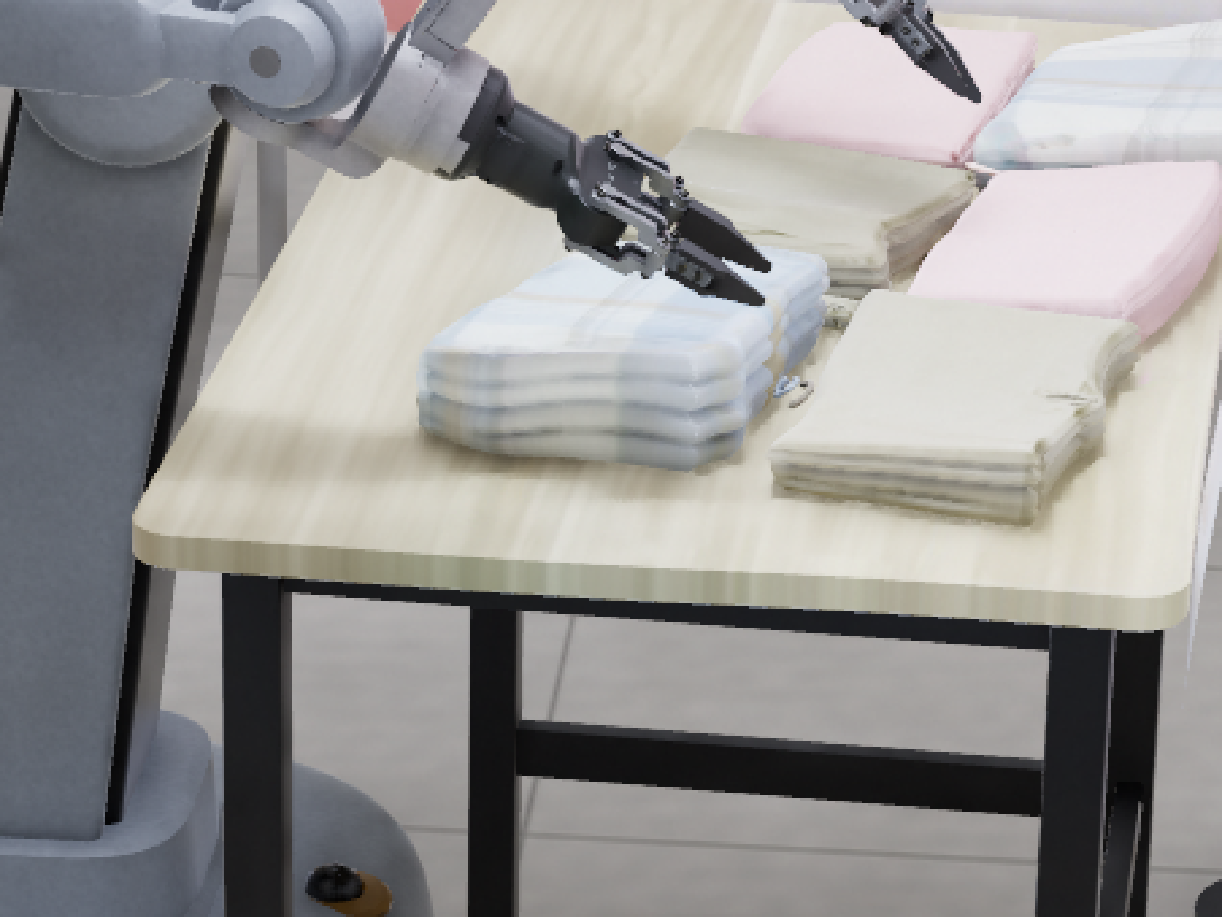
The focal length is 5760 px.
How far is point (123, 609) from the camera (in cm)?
372.4
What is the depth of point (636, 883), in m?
4.508
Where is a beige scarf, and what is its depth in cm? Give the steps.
Location: (974, 380)
Edges: (816, 389), (1105, 427)
Size in pixels = √((1105 - 816)² + (427 - 389)²) = 291 px
True size ≈ 17.2 cm
Depth = focal length · true size / size in pixels = 5760 · 17.2 / 291 = 340.5 cm
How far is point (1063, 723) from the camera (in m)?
3.292
